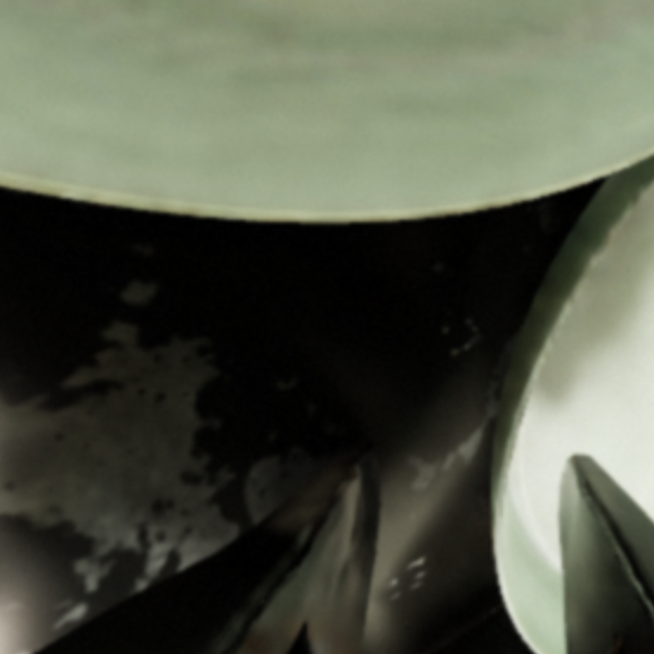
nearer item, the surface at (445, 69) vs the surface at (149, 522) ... surface at (445, 69)
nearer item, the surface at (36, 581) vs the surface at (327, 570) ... surface at (327, 570)
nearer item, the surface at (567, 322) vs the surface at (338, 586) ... surface at (338, 586)
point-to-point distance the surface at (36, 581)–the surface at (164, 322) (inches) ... 1.8
